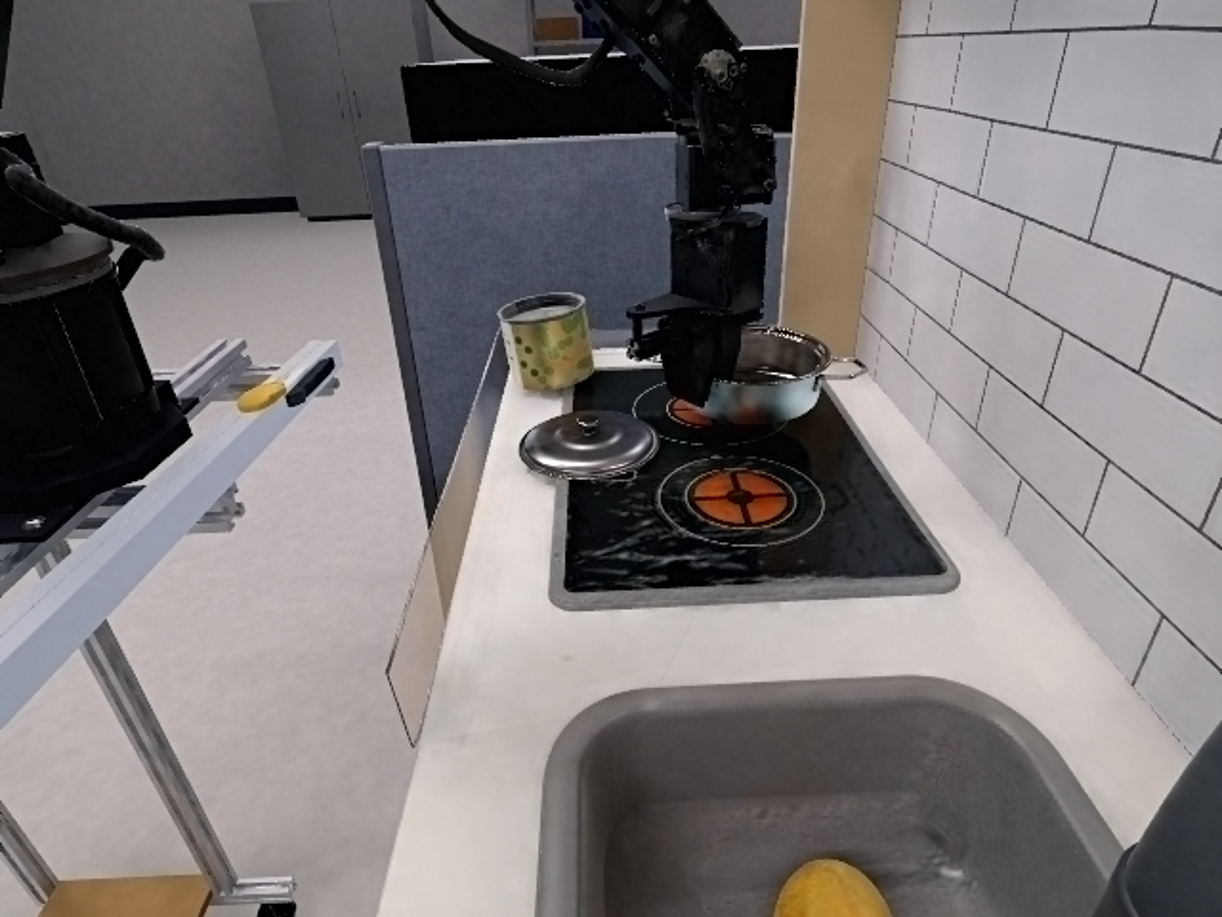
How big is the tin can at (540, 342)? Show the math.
Physical size ≈ 6.3 cm
Edges: (506, 347), (589, 336)
Size in pixels = √((589 − 506)² + (347 − 336)²) = 84 px
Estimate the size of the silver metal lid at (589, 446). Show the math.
Physical size ≈ 9.0 cm
Edges: (519, 446), (660, 446)
Size in pixels = 660 − 519 = 141 px
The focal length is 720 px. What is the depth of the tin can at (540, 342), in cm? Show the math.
Depth = focal length × physical size / size in pixels = 720 × 6.3 / 84 = 54.0 cm
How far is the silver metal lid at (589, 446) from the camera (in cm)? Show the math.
Depth = focal length × physical size / size in pixels = 720 × 9.0 / 141 = 46.0 cm
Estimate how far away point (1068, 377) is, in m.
0.31
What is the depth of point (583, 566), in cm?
35.4
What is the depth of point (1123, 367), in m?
0.28
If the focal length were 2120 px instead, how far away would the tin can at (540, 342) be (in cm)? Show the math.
Depth = focal length × physical size / size in pixels = 2120 × 6.3 / 84 = 159.0 cm
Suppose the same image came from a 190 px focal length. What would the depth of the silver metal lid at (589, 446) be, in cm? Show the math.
Depth = focal length × physical size / size in pixels = 190 × 9.0 / 141 = 12.1 cm
